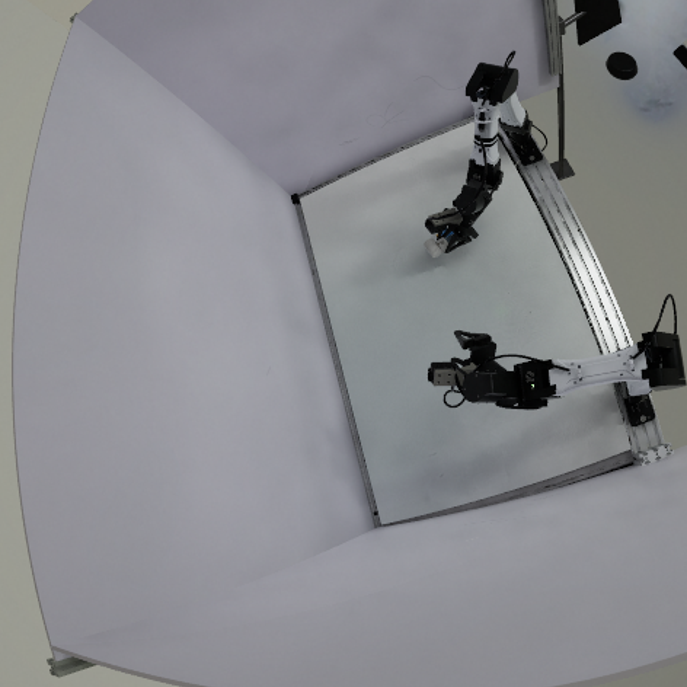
Figure out whether the surface at [498, 421] or the surface at [188, 495] is nearer the camera.
A) the surface at [188, 495]
B) the surface at [498, 421]

A

How far into the scene is the surface at [415, 552], counting from the camera?
A) 69.5 cm
B) 101.8 cm
C) 149.1 cm

A

In terms of distance to the camera, which is greater: the surface at [481, 550] or the surface at [210, 668]?
A) the surface at [210, 668]
B) the surface at [481, 550]

B

The surface at [558, 414] or the surface at [217, 430]: which one is farther away from the camera?
A) the surface at [558, 414]
B) the surface at [217, 430]

A

Estimate the distance that separates the surface at [210, 668] and the surface at [415, 552].
A) 27.4 cm
B) 15.8 cm
C) 9.1 cm
D) 47.3 cm

D

Between the surface at [481, 550] and the surface at [558, 414], how far is it?
A) 62.1 cm
B) 92.4 cm

A

